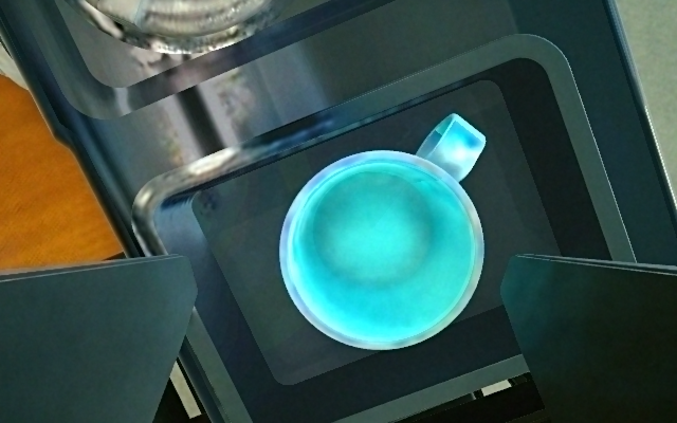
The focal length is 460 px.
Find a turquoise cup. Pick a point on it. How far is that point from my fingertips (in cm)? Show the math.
Where the fingertips would meet: at (349, 271), depth ~ 10.1 cm
Turquoise cup: at (404, 283), depth ~ 17.1 cm
Forward = object depth - fingertip depth = 17.1 - 10.1 = 7.0 cm
Right of the fingertips ~ 2.2 cm
Down from the fingertips ~ 1.4 cm
Total distance = sqrt(forward**2 + right**2 + down**2) = sqrt(7.0**2 + 2.2**2 + 1.4**2) = 7.5 cm
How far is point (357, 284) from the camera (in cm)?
17.5
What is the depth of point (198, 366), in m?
0.153
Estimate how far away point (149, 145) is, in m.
0.142
